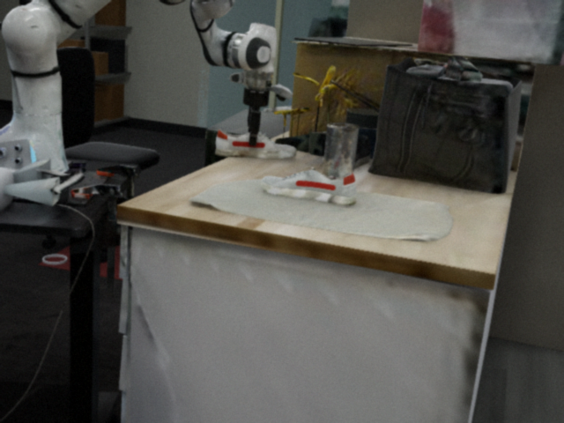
Relative to the camera, the pale cloth at column 224, row 196 sits at a depth of 1.73 metres.
Relative to the camera, the white red sneaker at column 263, row 147 sits at a depth of 2.18 metres.
Relative to the camera, the dark container at column 448, row 154 sits at a depth of 1.98 metres.
Relative to the camera, point column 444, row 224 sits at a depth of 1.66 metres.
Relative to the camera, point column 33, row 305 sits at a depth of 3.09 metres.
